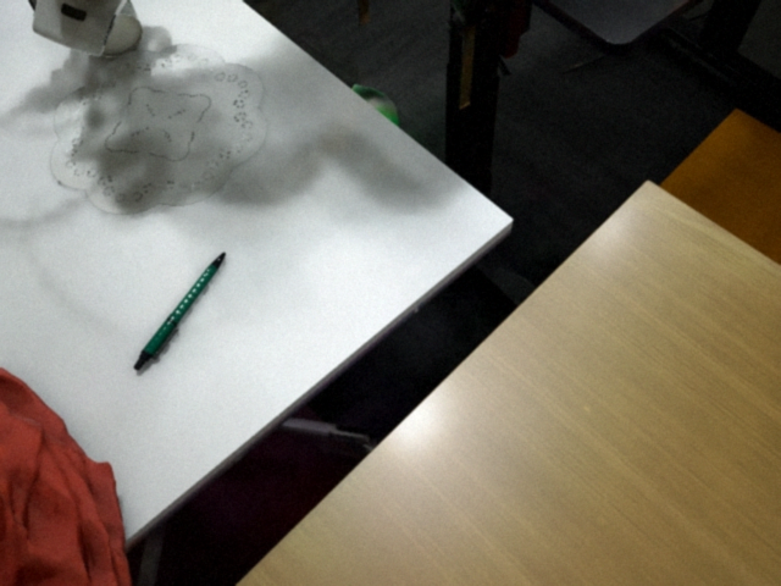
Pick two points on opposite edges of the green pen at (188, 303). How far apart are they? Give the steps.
Real span ≈ 14.0 cm
Edges: (136, 370), (225, 256)
Span in the image = sqrt((225 - 136)^2 + (370 - 256)^2) = 145 px
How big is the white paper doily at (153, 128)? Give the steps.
Real span ≈ 23.3 cm
Edges: (56, 143), (262, 113)
Span in the image = sqrt((262 - 56)^2 + (143 - 113)^2) = 208 px
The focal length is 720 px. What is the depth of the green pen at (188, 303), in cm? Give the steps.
Distance = focal length * real span / span in the image = 720 * 14.0 / 145 = 69.5 cm
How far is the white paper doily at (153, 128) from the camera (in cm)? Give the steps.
Distance = focal length * real span / span in the image = 720 * 23.3 / 208 = 80.7 cm
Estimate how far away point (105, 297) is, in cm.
71.0
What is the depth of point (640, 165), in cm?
165.5
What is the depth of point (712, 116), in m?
1.716
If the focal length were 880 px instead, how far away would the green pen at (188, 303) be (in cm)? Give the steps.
Distance = focal length * real span / span in the image = 880 * 14.0 / 145 = 85.0 cm
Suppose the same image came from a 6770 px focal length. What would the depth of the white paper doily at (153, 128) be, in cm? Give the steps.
Distance = focal length * real span / span in the image = 6770 * 23.3 / 208 = 758.4 cm
